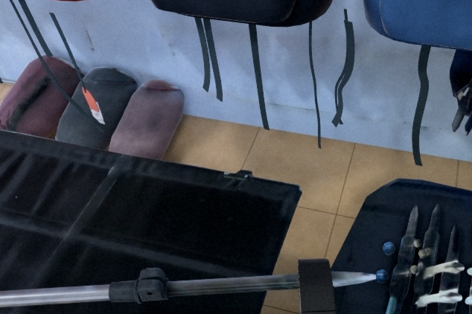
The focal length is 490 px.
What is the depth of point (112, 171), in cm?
76.0
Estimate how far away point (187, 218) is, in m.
0.699
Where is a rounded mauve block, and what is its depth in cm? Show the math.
Location: (148, 114)
Edges: (125, 109), (174, 133)
Size in the image = sqrt((174 - 125)**2 + (133 - 109)**2) = 55 px
Actual size ~ 15.5 cm
Depth = focal length * actual size / size in the image = 490 * 15.5 / 55 = 138.1 cm
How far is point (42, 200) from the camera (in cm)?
72.9
